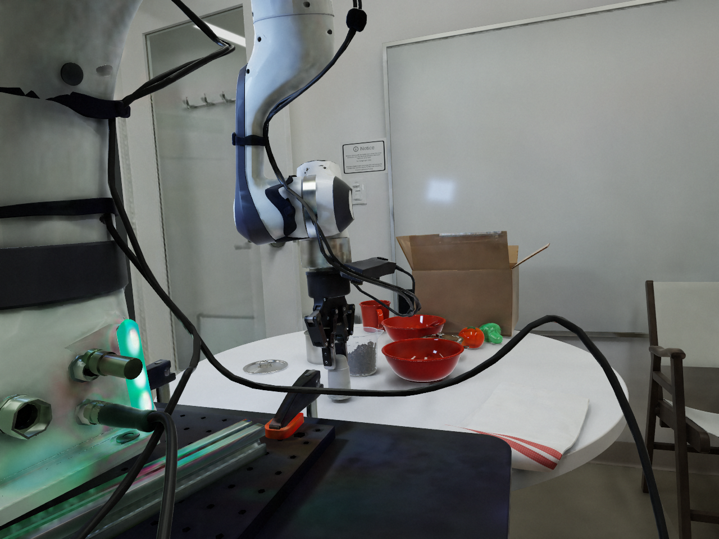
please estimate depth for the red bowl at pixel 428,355 100 cm
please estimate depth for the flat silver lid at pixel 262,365 107 cm
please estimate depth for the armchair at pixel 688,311 168 cm
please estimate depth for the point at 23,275 29 cm
